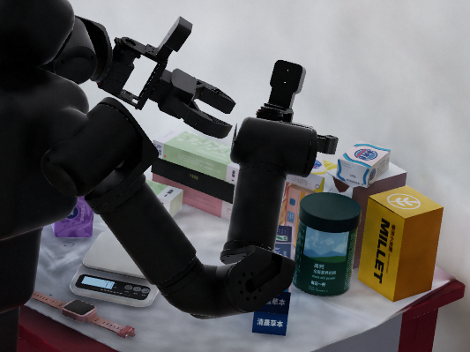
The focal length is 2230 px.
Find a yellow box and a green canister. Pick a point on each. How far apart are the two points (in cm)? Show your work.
Yellow box: at (400, 252), depth ≈ 373.1 cm
Green canister: at (331, 252), depth ≈ 372.7 cm
Offset across the image ≈ 11.5 cm
Depth offset = 373.1 - 372.7 = 0.4 cm
Straight-line distance = sqrt(offset across the image^2 + depth offset^2) = sqrt(11.5^2 + 0.4^2) = 11.5 cm
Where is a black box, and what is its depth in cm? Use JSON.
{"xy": [183, 175], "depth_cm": 400.7}
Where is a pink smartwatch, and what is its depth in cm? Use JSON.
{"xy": [82, 313], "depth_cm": 361.0}
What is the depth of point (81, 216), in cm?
385.0
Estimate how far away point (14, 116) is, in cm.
321.7
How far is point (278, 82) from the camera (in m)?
3.603
